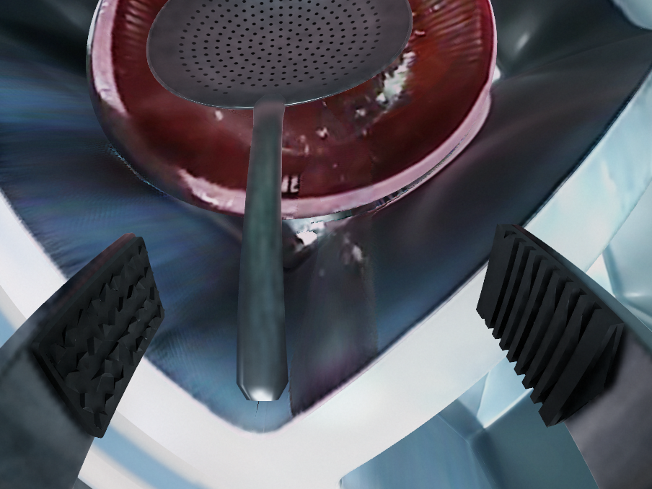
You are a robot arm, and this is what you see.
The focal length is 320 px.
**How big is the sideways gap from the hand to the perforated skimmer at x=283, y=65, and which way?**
1.4 inches left

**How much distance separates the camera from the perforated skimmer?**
12.0 inches

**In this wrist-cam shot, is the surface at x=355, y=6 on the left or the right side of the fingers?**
Right

